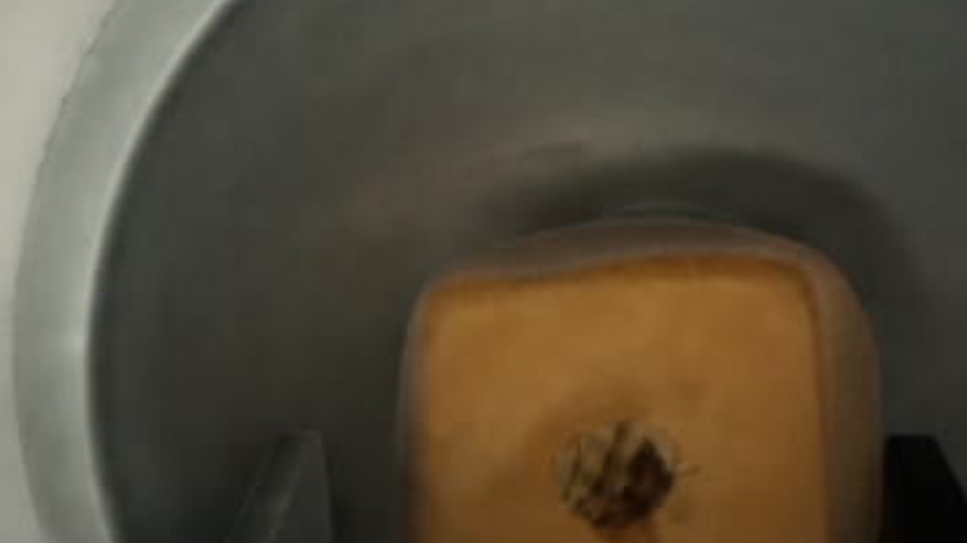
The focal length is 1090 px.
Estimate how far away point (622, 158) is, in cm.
18.5
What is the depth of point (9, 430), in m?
0.148
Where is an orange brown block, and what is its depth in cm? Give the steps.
Location: (733, 395)
Edge pixels: (397, 466), (882, 466)
Size in the image = 882 - 397 = 485 px
Real size: about 6.7 cm
Distance from the camera = focal length * real size / size in the image = 1090 * 6.7 / 485 = 15.1 cm
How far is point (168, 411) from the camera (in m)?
0.157
